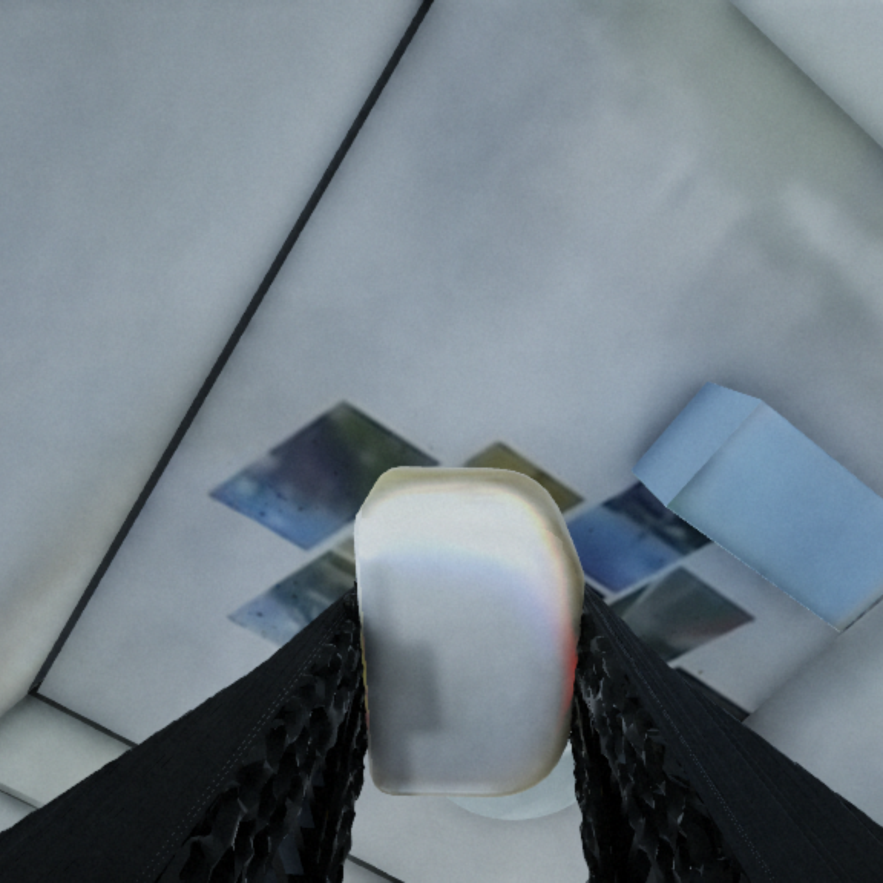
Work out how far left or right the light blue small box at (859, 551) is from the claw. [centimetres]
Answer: right: 9.9
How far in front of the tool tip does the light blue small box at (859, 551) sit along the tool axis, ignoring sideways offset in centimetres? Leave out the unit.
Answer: 2.7
